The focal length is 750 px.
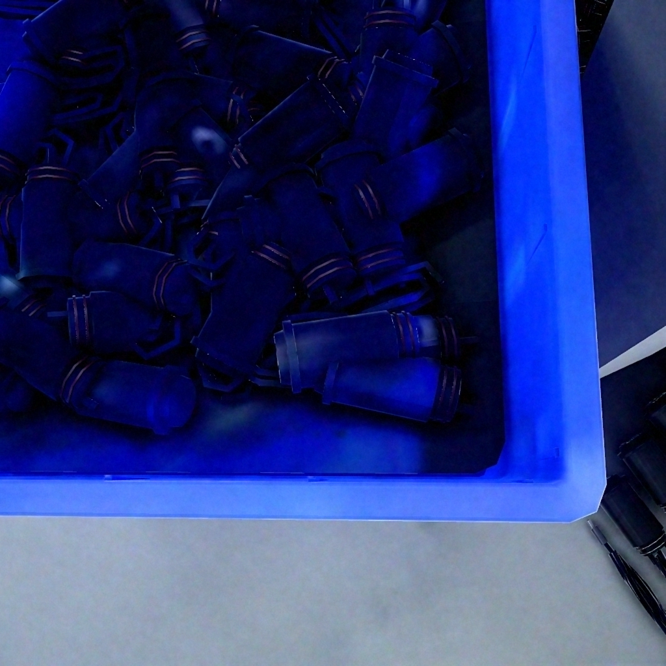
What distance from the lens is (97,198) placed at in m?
0.49

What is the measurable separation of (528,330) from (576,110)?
116mm

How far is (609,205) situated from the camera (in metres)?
0.46

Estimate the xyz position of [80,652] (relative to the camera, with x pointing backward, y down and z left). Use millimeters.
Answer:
(-885, 379, 299)

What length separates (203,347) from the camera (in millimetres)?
466

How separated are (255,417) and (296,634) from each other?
0.48m

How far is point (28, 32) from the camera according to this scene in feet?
1.75

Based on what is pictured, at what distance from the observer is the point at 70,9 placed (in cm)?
53.3

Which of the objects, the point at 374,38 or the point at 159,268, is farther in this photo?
the point at 374,38

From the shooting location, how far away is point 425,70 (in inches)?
18.94

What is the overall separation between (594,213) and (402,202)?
12.7 centimetres

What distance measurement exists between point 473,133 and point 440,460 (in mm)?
229

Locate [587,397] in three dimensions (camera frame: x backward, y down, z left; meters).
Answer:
(-0.320, 0.027, -0.109)

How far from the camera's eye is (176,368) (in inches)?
18.62

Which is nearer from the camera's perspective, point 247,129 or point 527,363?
point 527,363

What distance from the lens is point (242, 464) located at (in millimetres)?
481

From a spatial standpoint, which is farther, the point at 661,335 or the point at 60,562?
the point at 60,562

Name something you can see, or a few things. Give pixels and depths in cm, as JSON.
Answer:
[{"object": "black cylinder", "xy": [642, 466], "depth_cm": 82.7}]
